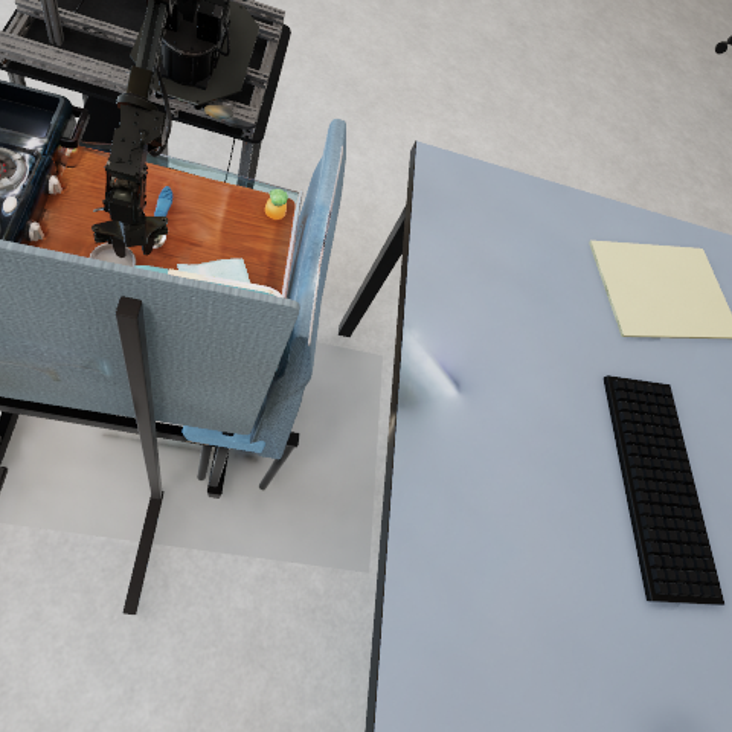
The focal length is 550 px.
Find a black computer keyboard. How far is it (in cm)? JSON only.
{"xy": [677, 508], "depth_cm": 86.9}
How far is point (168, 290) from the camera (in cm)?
53.5
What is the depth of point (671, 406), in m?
0.955
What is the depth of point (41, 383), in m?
0.789
